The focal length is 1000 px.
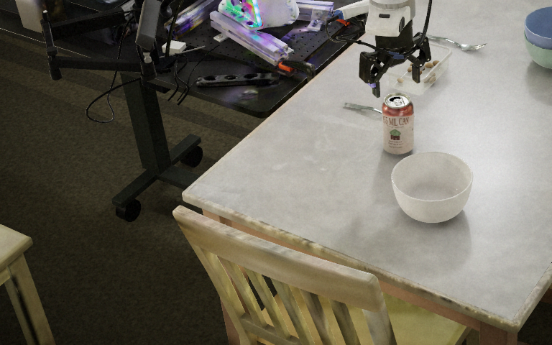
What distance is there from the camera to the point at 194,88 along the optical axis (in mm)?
2418

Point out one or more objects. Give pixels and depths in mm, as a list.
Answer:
- white bowl [428, 181]: 1980 mm
- fork [463, 46]: 2393 mm

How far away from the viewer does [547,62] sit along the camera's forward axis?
2.241m

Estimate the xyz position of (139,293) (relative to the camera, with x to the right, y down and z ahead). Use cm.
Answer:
(-40.1, 35.7, 293.1)

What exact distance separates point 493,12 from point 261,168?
811 millimetres

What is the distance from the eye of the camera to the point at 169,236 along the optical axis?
3.119m

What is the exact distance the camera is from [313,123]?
7.262 feet

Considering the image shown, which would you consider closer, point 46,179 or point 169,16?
point 169,16

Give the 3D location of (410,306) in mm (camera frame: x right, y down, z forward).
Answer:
(292, 290, 2155)

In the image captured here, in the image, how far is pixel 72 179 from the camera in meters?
3.412

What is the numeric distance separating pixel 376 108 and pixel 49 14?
38.15 inches

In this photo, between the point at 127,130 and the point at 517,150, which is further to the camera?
the point at 127,130

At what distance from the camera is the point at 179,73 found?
248.1cm

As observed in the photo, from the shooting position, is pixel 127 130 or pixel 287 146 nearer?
pixel 287 146

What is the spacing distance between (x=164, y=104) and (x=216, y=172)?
5.426ft

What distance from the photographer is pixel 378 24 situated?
1850mm

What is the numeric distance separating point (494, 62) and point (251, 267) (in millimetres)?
888

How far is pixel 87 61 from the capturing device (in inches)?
84.15
